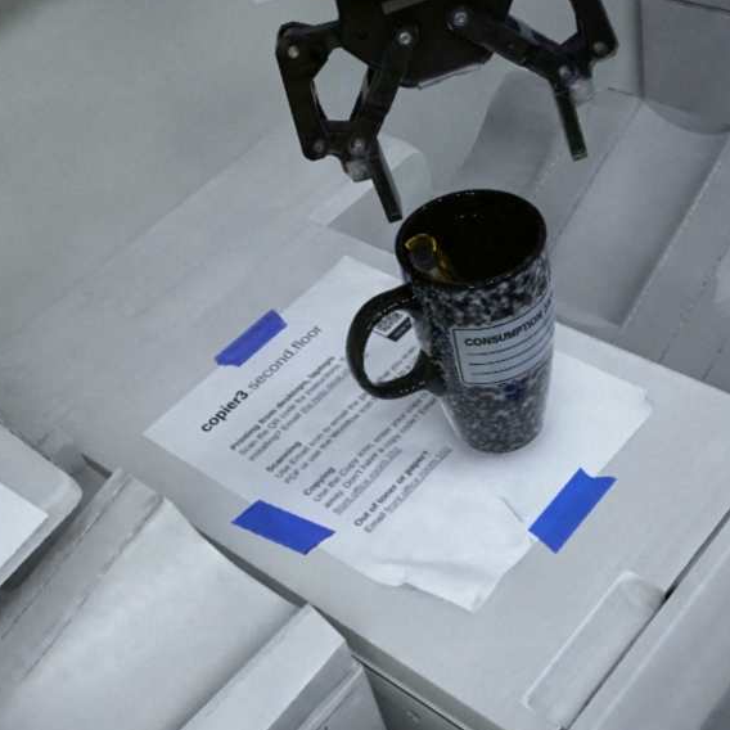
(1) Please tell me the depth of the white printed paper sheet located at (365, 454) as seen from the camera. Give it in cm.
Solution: 83.0
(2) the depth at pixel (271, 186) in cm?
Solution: 106.3
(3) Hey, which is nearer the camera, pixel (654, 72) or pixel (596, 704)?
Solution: pixel (596, 704)
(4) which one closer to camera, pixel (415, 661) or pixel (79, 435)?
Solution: pixel (415, 661)
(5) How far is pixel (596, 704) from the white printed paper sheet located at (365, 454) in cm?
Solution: 22.9
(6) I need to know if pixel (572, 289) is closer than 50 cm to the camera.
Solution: No
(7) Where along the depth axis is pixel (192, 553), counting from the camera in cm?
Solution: 74.0
